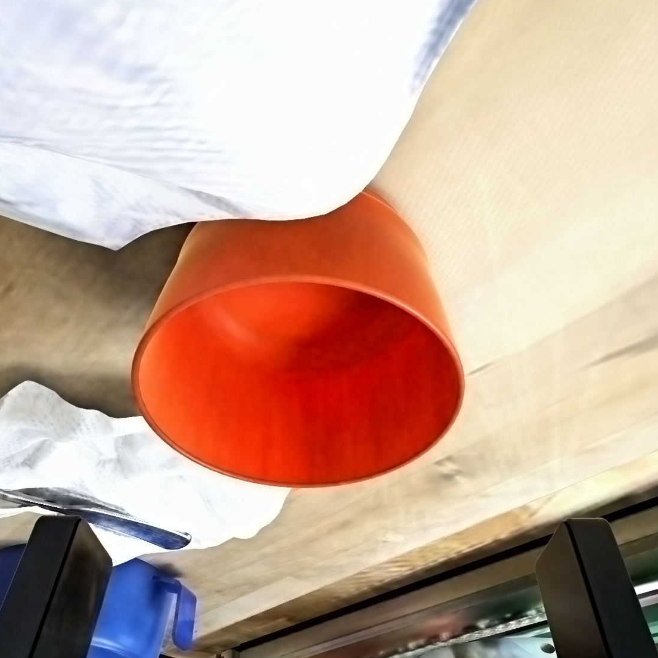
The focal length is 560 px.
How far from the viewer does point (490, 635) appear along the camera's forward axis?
1.291 feet

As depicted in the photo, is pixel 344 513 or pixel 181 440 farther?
pixel 344 513

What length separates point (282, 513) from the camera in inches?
10.46

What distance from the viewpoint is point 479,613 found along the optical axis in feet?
1.28

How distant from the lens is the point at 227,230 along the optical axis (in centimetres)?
11.8

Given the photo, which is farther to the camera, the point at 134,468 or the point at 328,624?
the point at 328,624

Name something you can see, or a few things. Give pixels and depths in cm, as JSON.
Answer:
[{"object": "orange bowl", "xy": [321, 358], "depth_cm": 17.7}, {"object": "metal spoon", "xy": [174, 540], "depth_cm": 27.2}]

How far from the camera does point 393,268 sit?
0.11 metres

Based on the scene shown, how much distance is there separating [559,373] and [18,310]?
0.590ft

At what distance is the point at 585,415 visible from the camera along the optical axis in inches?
8.34

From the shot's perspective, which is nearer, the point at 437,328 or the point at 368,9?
the point at 368,9

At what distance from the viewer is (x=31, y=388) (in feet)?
0.62

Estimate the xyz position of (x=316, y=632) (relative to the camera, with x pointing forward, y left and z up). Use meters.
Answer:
(0.489, 0.011, -0.263)

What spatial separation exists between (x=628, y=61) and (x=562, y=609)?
114mm

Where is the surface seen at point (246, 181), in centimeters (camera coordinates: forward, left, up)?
(6.6, 1.0, 1.7)

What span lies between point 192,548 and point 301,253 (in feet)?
0.75

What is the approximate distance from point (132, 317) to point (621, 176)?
145 mm

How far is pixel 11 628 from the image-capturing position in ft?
0.28
